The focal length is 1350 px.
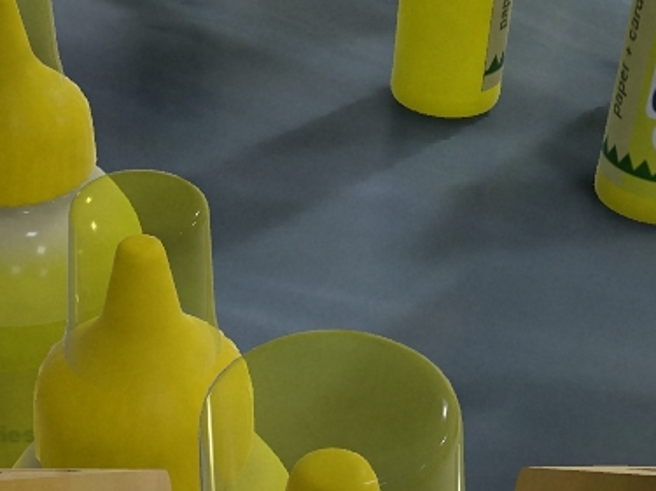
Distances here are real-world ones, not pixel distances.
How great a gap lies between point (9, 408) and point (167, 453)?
0.196 feet

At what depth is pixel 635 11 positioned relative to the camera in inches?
13.09

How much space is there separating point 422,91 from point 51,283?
24.1 cm

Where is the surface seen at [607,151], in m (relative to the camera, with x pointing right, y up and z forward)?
(0.073, 0.025, 0.353)

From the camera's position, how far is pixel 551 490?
0.071m

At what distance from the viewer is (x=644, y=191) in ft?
1.139

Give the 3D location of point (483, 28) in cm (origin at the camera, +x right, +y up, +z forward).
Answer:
(4.4, 6.1, 38.3)

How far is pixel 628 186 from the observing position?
1.145 feet

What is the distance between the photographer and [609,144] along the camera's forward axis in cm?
35.2

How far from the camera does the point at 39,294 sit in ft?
0.544

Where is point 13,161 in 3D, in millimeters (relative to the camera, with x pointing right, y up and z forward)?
(-38, 10, 161)

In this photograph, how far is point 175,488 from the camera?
123 millimetres

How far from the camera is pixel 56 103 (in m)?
0.164

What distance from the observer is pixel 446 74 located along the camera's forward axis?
38.8 centimetres
